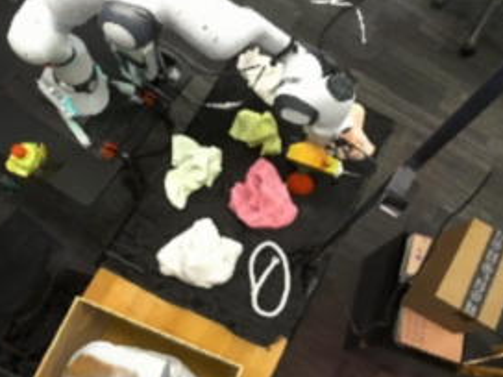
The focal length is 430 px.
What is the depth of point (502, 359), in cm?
219.7
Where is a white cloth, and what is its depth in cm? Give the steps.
Pixel: (185, 261)
Edges: (175, 237), (227, 279)
Size in pixels = sqrt((227 - 175)^2 + (279 - 237)^2) = 67 px
Actual size ≈ 19.9 cm
Distance from the camera = focal length * actual size / size in pixels = 430 * 19.9 / 67 = 127.7 cm
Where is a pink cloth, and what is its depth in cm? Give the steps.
Pixel: (263, 198)
Edges: (245, 181), (288, 224)
Size in pixels = sqrt((288 - 245)^2 + (224 - 181)^2) = 61 px
Actual size ≈ 18.7 cm
Distance from the camera = focal length * actual size / size in pixels = 430 * 18.7 / 61 = 131.8 cm
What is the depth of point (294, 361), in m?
2.113
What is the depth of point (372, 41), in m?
2.621
